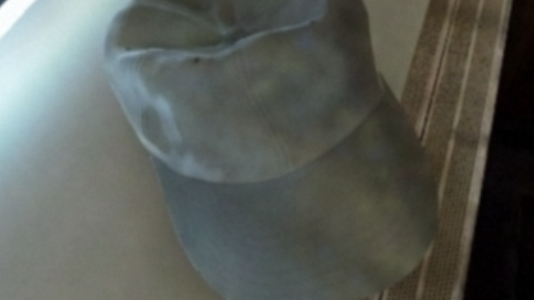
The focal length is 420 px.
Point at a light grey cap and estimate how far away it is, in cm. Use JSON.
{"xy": [274, 171], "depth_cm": 24.4}
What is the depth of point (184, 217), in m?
0.261
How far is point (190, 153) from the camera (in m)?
0.259
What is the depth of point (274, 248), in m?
0.229
